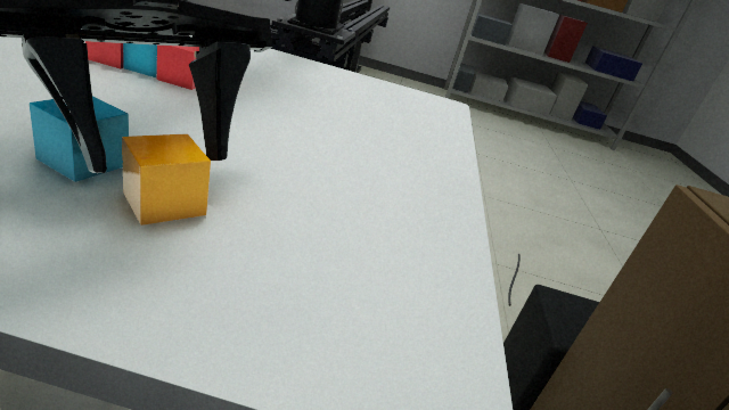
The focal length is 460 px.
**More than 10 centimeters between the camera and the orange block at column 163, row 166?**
Yes

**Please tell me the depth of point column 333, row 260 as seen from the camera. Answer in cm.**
28.3 centimeters

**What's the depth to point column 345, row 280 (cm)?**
26.8 centimeters

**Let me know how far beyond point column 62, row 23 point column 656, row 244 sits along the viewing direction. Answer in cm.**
55.3 centimeters

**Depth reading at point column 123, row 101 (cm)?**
41.1 centimeters

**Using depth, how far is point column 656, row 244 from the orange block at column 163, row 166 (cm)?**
83.3 centimeters

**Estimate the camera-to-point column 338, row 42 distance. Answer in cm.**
74.4 centimeters

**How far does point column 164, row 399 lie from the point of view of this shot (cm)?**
19.1 centimeters

